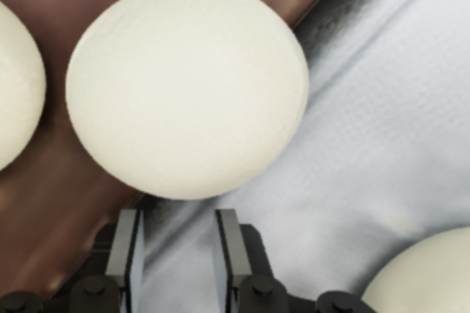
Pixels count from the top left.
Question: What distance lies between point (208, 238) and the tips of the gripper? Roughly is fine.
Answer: Roughly 2 centimeters.

